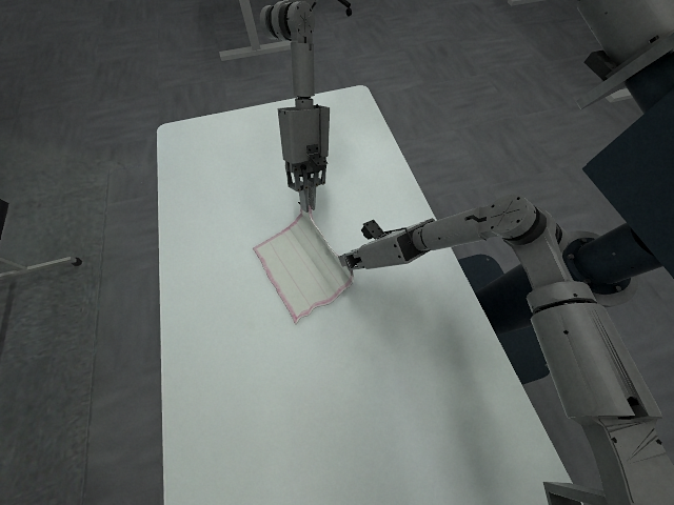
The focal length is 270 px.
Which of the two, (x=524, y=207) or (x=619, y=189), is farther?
(x=619, y=189)

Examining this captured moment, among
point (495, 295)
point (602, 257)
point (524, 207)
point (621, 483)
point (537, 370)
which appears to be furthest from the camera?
point (537, 370)

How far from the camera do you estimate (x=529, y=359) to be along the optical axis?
1.05m

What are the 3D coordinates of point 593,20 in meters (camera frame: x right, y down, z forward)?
(0.368, -0.334, 0.392)

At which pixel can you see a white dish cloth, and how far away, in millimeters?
(304, 287), 653 millimeters

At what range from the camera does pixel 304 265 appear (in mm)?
676

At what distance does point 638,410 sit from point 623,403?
1.3 cm

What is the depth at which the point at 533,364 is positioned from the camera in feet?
3.43

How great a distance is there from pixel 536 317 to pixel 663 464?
0.12 meters

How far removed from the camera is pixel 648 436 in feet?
0.64

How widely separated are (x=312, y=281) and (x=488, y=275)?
902 millimetres

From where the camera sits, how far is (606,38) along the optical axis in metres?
0.39

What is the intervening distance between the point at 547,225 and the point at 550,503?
0.28 m

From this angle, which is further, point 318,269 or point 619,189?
point 318,269

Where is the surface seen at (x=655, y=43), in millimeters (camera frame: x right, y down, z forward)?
(398, -261, 341)

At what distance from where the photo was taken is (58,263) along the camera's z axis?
1.42 metres

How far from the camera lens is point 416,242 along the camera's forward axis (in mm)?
394

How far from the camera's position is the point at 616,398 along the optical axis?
198 millimetres
